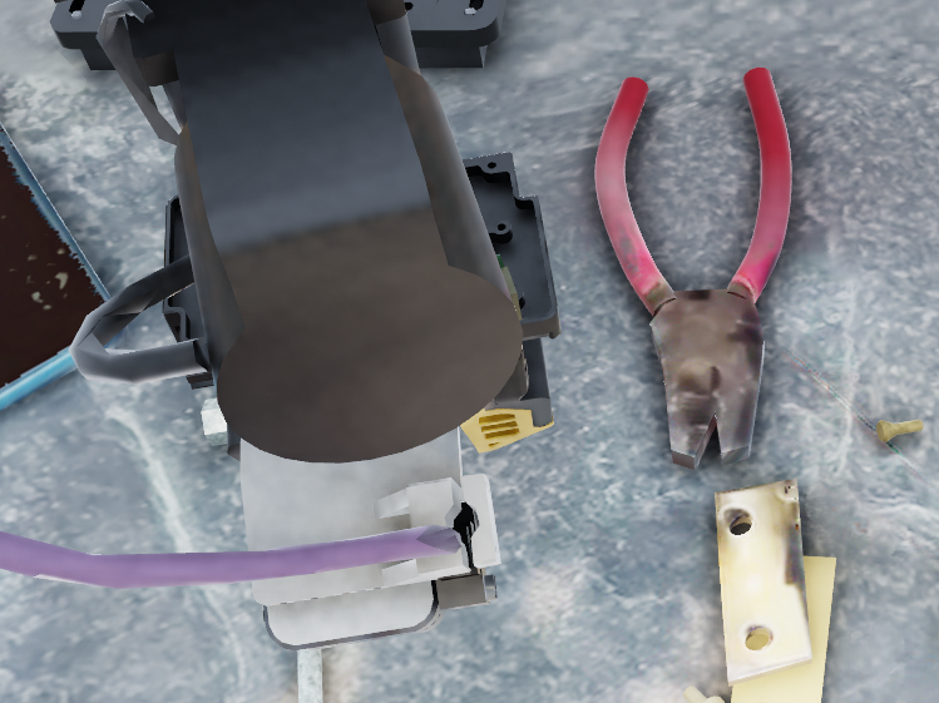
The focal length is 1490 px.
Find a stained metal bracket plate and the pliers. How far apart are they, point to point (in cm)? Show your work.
Stained metal bracket plate: at (749, 579), depth ≈ 47.7 cm
Pliers: at (720, 380), depth ≈ 52.3 cm
Offset across the image ≈ 6.1 cm
Depth offset = 52.3 - 47.7 = 4.6 cm
Total distance = √(offset across the image² + depth offset²) = √(6.1² + 4.6²) = 7.6 cm
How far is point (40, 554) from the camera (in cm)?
27.1
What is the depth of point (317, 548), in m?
0.292
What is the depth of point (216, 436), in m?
0.531
